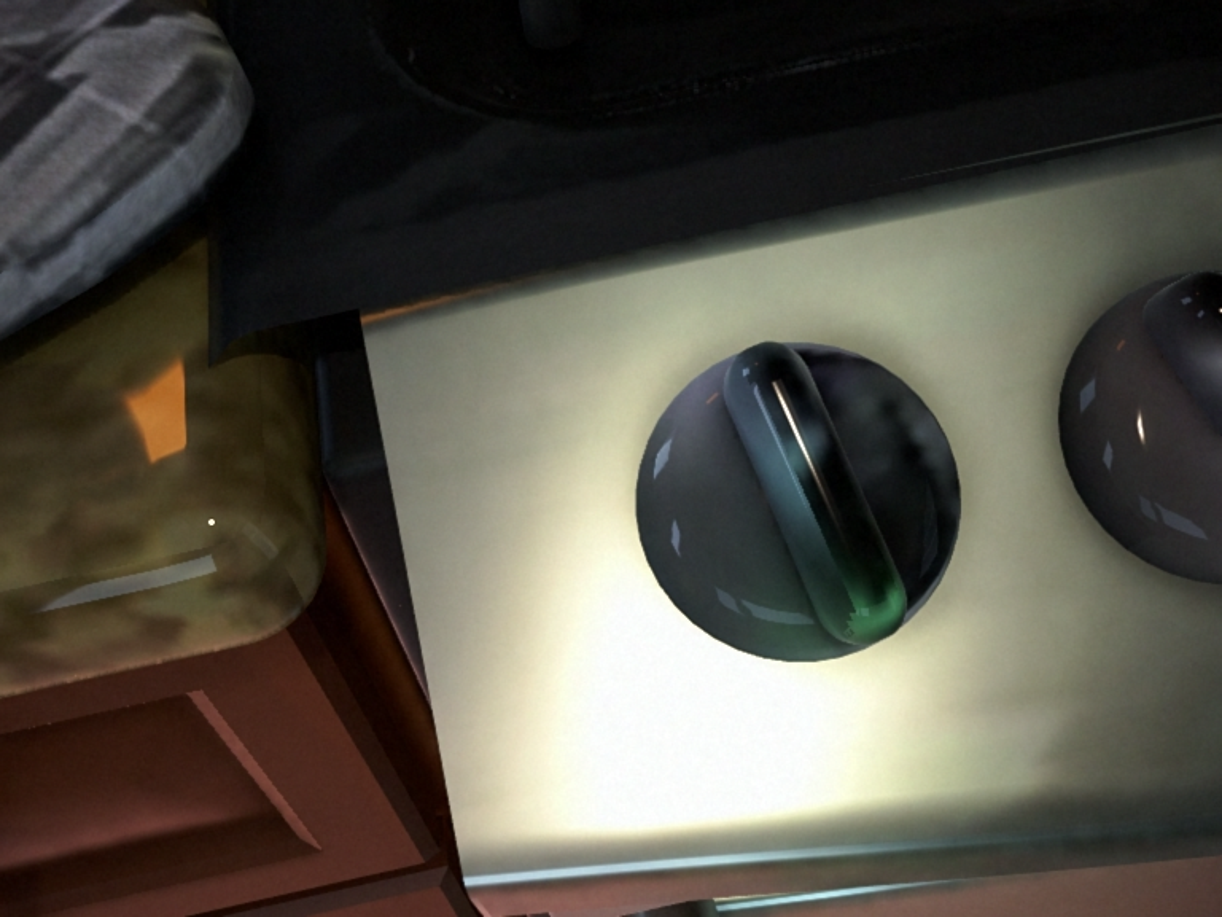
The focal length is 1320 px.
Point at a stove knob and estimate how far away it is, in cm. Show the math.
Location: (766, 494)
Edges: (644, 451), (953, 554)
Span in the image = sqrt((953 - 644)**2 + (554 - 451)**2) = 326 px
Actual span ~ 4.9 cm
Distance = focal length * actual span / span in the image = 1320 * 4.9 / 326 = 19.8 cm
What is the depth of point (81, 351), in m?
0.222
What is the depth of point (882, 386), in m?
0.200
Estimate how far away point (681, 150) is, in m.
0.228
